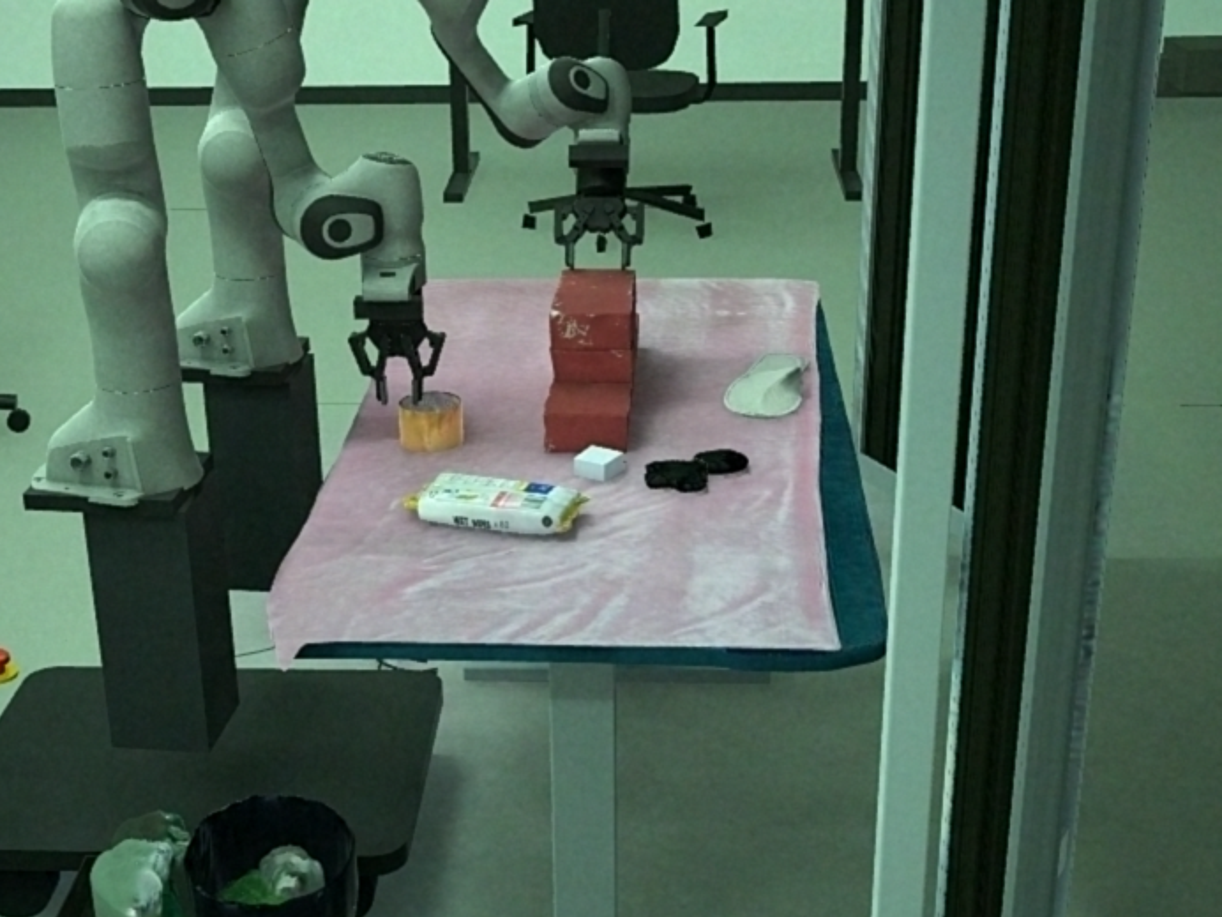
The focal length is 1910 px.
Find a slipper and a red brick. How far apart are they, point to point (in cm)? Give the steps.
Slipper: at (770, 400), depth ≈ 277.0 cm
Red brick: at (590, 324), depth ≈ 269.4 cm
Offset in the image plane ≈ 28.2 cm
Depth offset = 277.0 - 269.4 = 7.6 cm
Total distance = sqrt(offset in the image plane^2 + depth offset^2) = sqrt(28.2^2 + 7.6^2) = 29.2 cm
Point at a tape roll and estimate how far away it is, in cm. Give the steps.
Position in the image: (428, 431)
Edge pixels: (399, 421), (462, 421)
Size in the image = 462 - 399 = 63 px
Actual size ≈ 8.8 cm
Depth = focal length * actual size / size in the image = 1910 * 8.8 / 63 = 266.8 cm
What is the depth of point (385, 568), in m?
2.31
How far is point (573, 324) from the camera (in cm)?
269.8
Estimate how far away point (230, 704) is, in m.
2.71
